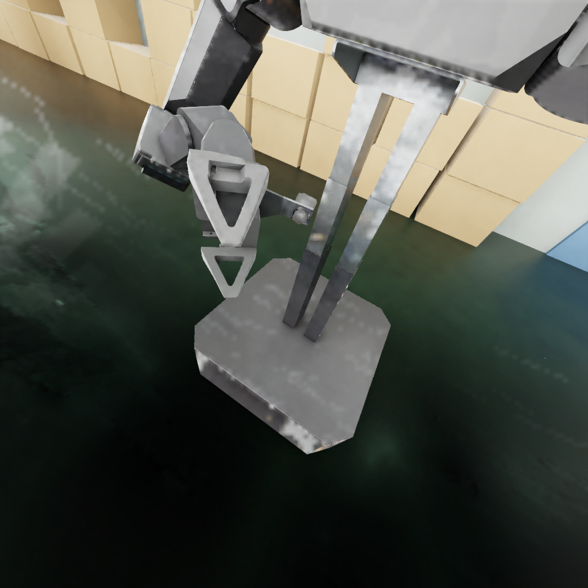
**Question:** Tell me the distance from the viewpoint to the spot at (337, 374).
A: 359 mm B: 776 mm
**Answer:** B

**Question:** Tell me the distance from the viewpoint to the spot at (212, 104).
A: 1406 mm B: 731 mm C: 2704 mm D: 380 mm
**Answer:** D

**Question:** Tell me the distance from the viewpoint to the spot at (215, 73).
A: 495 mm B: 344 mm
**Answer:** B

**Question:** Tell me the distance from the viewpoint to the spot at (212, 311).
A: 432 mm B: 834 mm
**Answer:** B

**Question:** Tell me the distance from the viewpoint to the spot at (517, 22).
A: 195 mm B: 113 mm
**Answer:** A

